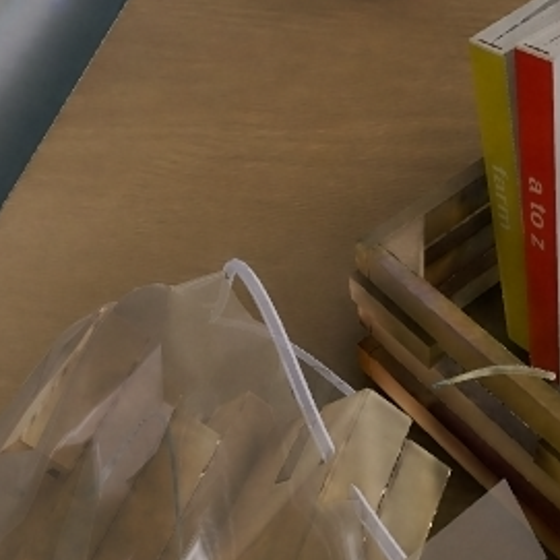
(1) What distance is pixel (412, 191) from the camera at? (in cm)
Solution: 33.7 cm
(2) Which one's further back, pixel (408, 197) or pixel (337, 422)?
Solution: pixel (408, 197)
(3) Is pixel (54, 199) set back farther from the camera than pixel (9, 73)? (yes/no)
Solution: no
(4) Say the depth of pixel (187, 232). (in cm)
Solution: 34.0 cm
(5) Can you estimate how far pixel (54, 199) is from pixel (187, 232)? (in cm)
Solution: 5.5 cm
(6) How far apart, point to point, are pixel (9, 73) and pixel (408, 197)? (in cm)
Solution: 26.9 cm
